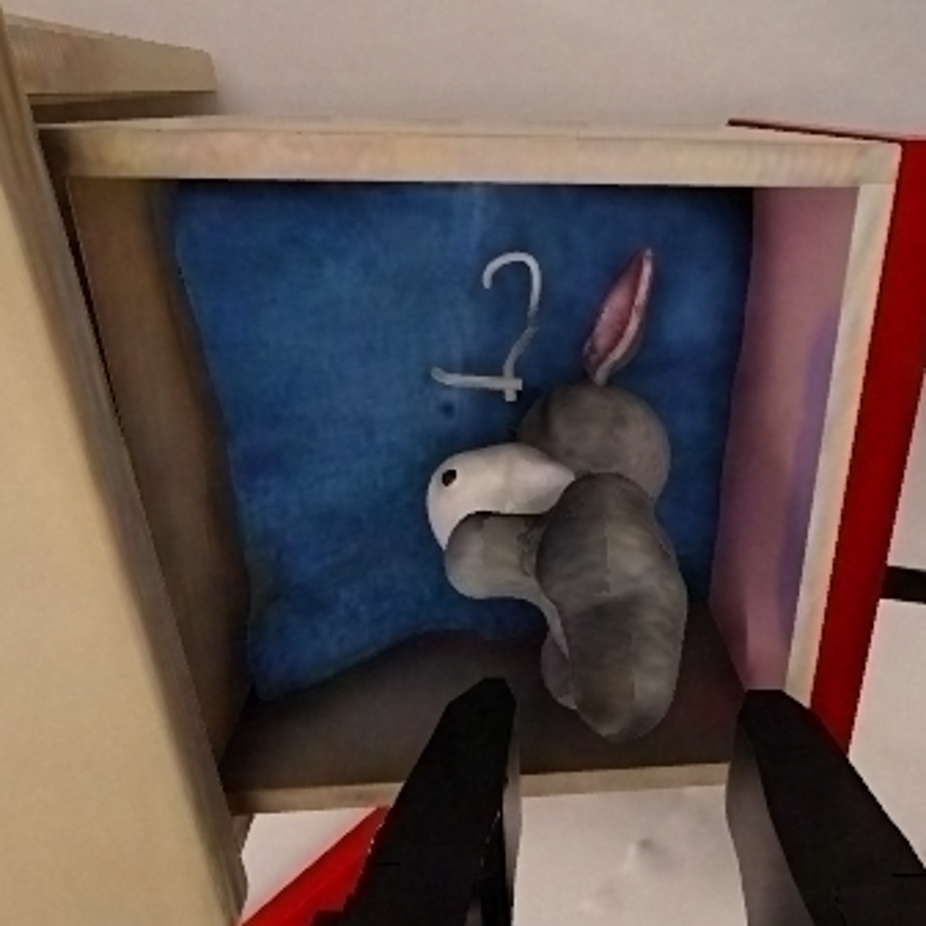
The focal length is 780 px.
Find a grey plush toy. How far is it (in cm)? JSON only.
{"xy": [603, 594], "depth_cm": 11.8}
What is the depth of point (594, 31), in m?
0.174
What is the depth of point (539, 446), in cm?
14.3
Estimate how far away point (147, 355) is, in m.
0.118
